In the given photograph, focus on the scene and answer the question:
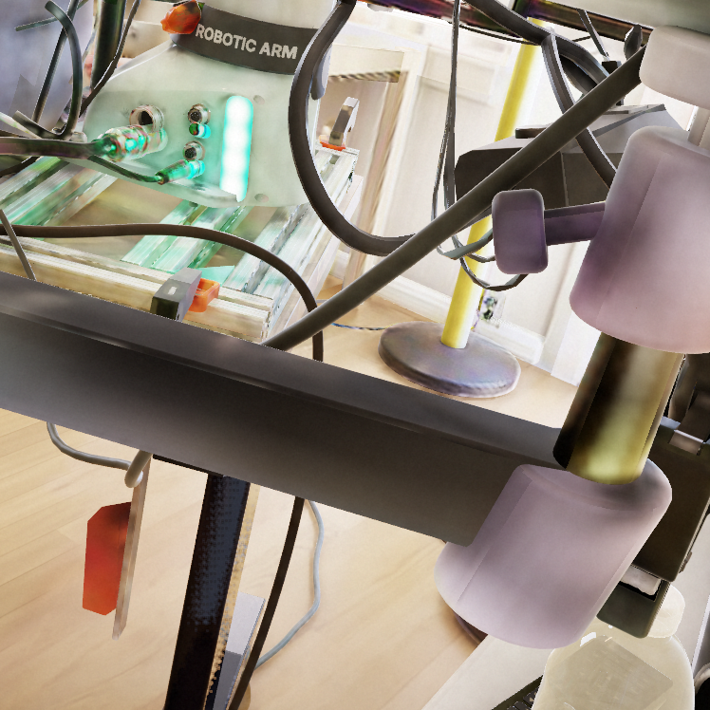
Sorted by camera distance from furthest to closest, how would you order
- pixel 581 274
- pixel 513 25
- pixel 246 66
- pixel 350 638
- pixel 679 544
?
pixel 350 638
pixel 246 66
pixel 679 544
pixel 513 25
pixel 581 274

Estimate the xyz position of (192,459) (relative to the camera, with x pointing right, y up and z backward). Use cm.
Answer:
(-3.2, -2.1, -21.0)

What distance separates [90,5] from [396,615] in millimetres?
1087

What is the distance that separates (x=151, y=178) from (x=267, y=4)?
0.159m

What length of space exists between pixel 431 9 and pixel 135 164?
1.344 ft

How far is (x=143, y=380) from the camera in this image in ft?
0.673

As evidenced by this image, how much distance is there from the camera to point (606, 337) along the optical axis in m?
0.189

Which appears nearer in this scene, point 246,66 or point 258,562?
point 246,66

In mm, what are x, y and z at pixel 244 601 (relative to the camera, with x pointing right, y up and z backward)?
(-149, -332, -1437)

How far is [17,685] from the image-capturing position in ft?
4.662

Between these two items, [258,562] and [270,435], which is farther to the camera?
[258,562]

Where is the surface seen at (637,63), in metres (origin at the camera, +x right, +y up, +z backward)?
(0.048, 0.049, -0.184)

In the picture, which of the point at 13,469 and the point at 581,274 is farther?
the point at 13,469

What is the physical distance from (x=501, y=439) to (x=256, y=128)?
2.224ft

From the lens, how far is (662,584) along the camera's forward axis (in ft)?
1.364

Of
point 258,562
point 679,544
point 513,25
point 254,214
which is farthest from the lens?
point 258,562

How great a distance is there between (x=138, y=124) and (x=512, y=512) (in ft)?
2.357

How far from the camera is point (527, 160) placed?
0.635ft

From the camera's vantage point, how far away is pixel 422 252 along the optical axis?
0.206m

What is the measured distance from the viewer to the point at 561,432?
0.200 metres

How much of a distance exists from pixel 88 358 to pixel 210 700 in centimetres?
102.3

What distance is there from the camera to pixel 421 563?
74.45 inches

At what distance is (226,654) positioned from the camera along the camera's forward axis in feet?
4.281
